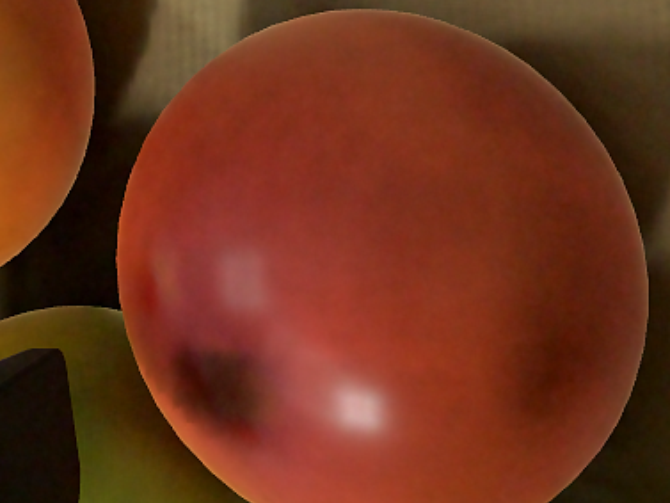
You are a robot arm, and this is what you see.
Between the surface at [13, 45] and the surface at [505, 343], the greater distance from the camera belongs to the surface at [13, 45].
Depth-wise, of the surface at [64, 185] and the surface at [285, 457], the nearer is the surface at [285, 457].
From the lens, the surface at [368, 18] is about 11.6 centimeters away.
